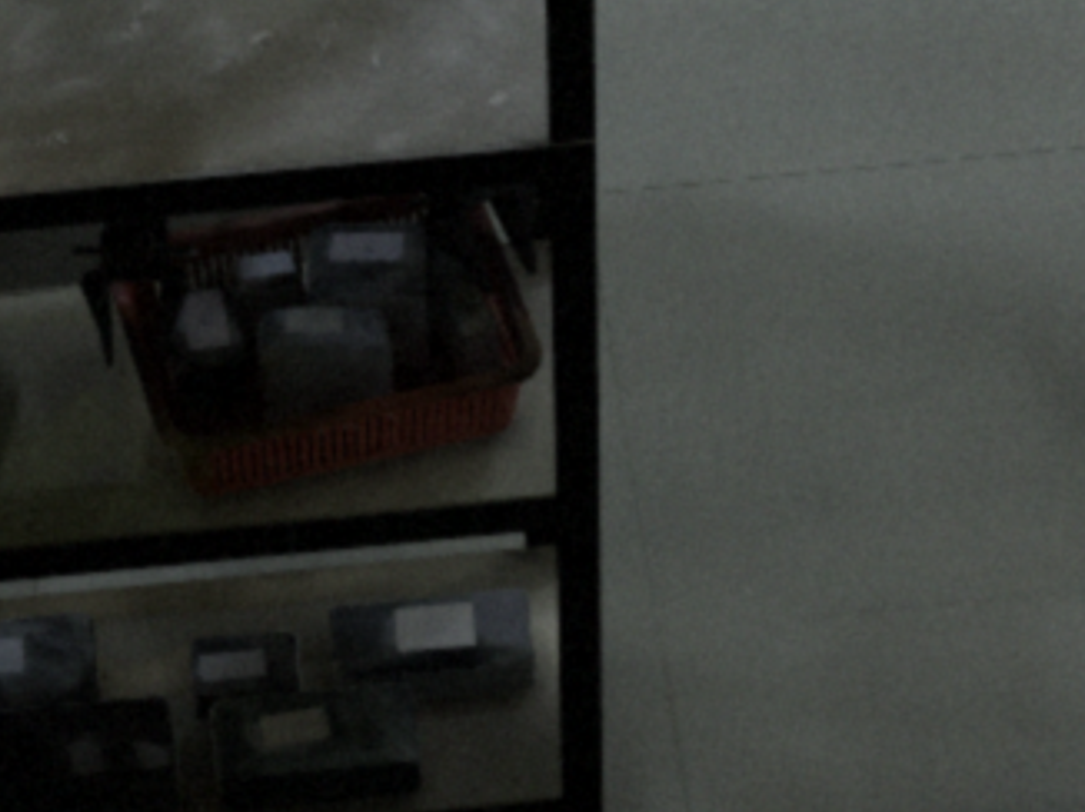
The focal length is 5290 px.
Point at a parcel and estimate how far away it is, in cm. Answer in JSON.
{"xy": [490, 637], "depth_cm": 489.2}
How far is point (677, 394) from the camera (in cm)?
534.2
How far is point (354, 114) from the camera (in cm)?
423.0
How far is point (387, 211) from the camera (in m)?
4.64
